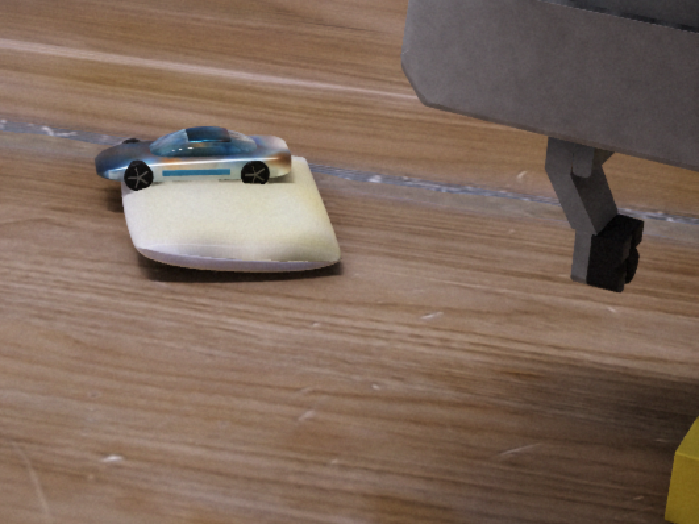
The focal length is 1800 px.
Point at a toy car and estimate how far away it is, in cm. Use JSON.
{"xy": [234, 154], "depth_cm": 70.5}
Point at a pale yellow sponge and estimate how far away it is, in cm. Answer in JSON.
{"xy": [191, 237], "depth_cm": 65.6}
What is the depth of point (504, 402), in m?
0.595
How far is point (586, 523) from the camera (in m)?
0.536
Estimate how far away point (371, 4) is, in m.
0.945
